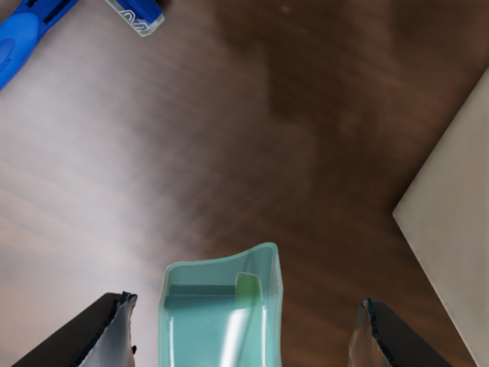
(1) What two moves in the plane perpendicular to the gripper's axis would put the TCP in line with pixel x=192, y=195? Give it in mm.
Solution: left by 17 mm; down by 15 mm
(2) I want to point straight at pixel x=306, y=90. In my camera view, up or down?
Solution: up
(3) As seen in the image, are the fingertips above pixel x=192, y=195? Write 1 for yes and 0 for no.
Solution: 0
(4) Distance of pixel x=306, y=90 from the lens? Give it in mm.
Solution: 154 mm
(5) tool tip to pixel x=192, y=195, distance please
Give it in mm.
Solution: 76 mm
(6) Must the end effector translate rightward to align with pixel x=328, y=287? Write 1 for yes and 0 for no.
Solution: 1
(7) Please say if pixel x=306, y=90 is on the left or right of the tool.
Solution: right
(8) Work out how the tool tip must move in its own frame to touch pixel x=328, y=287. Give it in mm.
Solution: right by 29 mm; down by 51 mm; forward by 71 mm
